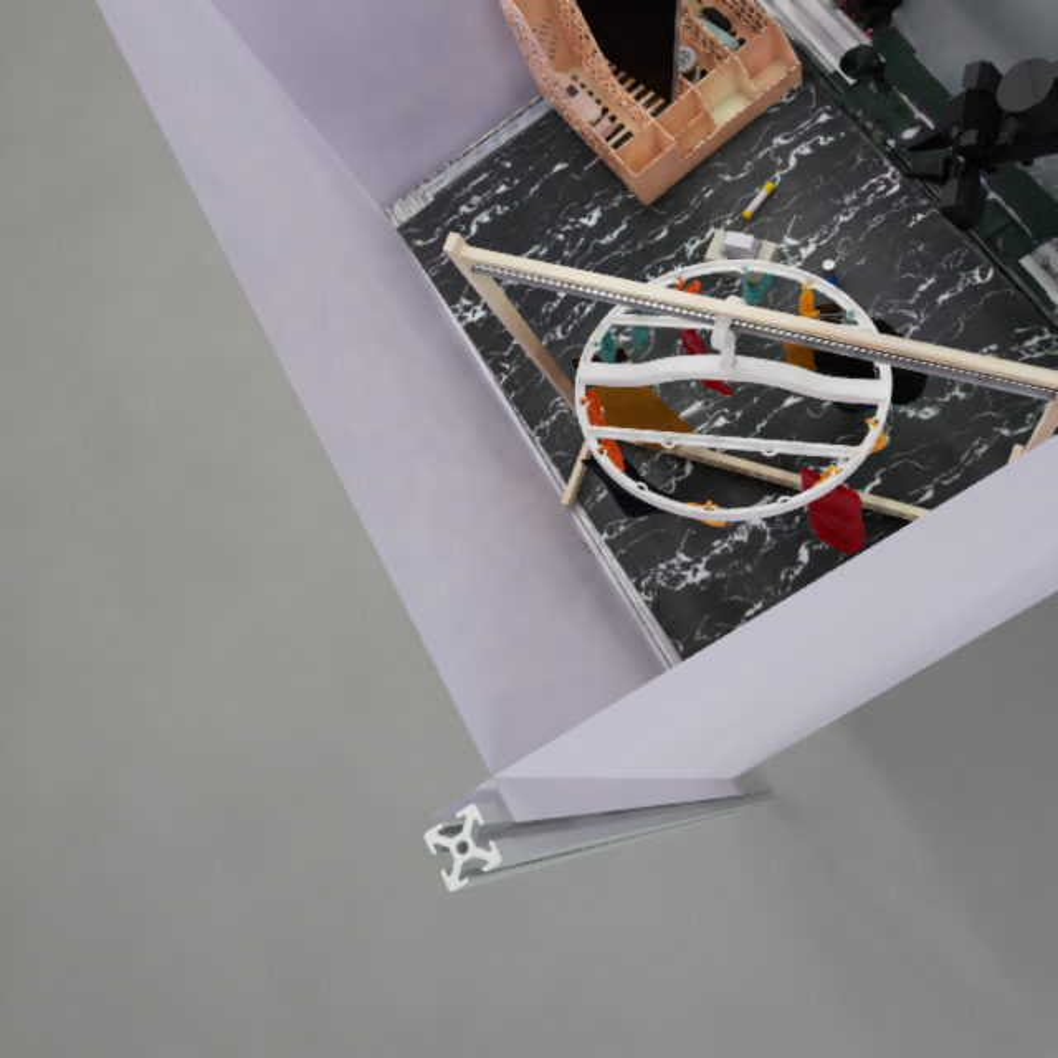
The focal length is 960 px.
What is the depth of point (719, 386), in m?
1.387
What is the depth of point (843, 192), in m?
1.525
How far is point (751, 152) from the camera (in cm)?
159.2
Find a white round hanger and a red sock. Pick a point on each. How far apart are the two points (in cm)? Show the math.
White round hanger: pixel (686, 369), depth ≈ 101.8 cm
Red sock: pixel (837, 523), depth ≈ 119.1 cm
Offset across the image ≈ 26.9 cm
Depth offset = 119.1 - 101.8 = 17.3 cm
Total distance = √(offset across the image² + depth offset²) = √(26.9² + 17.3²) = 32.0 cm
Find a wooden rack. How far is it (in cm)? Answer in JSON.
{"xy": [948, 364], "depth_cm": 83.0}
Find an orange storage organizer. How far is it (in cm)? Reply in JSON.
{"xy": [655, 151], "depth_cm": 162.5}
